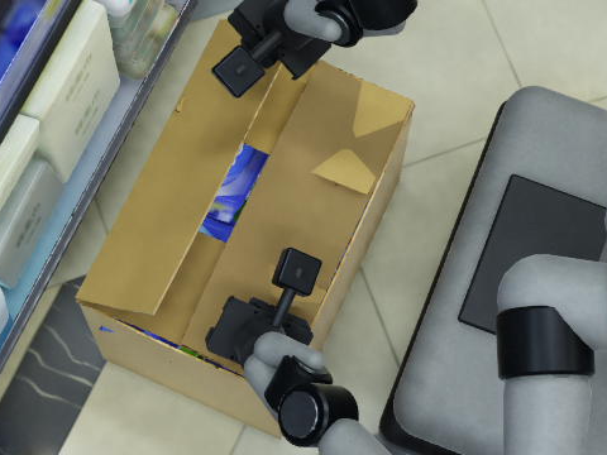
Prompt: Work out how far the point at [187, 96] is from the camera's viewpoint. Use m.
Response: 1.97 m

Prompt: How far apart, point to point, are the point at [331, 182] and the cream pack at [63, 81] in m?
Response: 0.33 m

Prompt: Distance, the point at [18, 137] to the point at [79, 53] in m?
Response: 0.12 m

